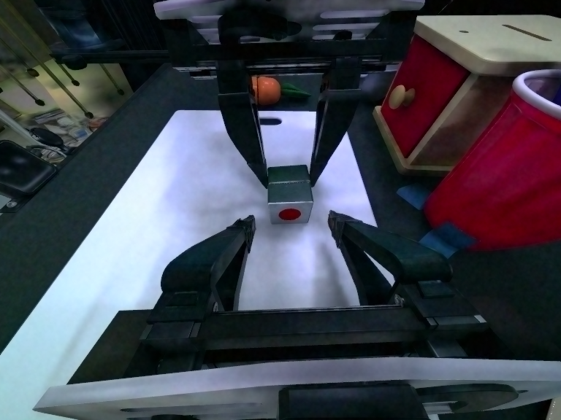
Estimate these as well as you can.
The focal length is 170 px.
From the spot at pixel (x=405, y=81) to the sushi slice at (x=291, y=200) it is 23 cm.
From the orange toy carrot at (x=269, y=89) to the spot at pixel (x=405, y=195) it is 25 cm.
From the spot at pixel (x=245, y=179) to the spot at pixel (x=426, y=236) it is 19 cm.
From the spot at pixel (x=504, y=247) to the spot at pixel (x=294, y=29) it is 22 cm.
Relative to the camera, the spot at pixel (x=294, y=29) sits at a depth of 11 cm.
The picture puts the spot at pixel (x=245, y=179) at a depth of 20 cm.
